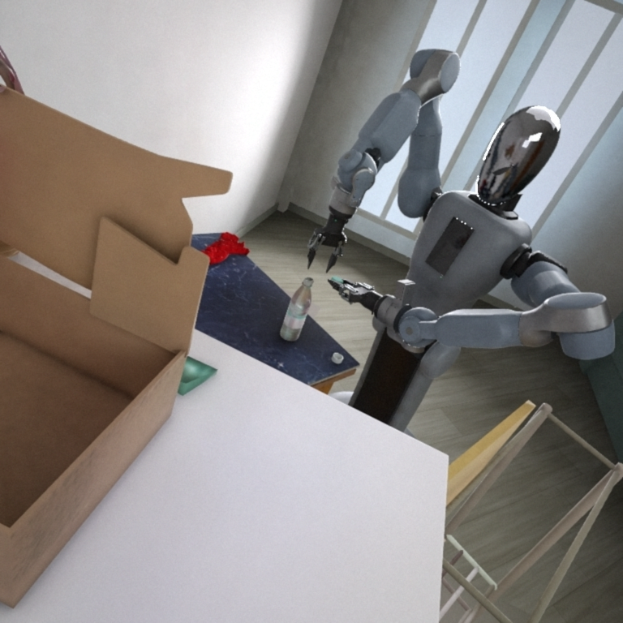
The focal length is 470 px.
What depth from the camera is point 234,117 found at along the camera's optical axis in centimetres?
250.2

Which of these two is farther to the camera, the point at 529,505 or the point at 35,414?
the point at 529,505

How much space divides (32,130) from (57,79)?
41.69 inches

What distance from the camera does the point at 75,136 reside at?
17.01 inches

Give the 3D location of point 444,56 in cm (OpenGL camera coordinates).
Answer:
(33.3, 63.7, -118.2)

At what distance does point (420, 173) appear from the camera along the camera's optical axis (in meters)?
1.343

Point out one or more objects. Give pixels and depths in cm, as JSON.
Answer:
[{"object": "water bottle", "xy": [293, 328], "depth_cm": 141.5}, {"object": "bright red scarf", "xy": [225, 248], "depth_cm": 173.4}]

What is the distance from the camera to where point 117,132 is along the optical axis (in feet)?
5.386

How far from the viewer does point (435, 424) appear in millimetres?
2546

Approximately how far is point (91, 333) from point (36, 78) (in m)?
1.062

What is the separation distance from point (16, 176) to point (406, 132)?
0.952 m

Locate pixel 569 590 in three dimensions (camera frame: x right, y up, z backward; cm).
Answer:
(107.8, -116.6, -197.6)

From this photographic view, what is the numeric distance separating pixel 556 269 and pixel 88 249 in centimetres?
103.7

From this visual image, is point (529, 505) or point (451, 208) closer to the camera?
point (451, 208)

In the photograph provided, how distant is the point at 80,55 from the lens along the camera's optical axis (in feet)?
4.367

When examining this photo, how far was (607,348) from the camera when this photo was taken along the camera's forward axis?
0.868m

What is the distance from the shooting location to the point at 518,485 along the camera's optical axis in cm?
238.6

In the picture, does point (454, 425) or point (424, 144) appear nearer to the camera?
point (424, 144)
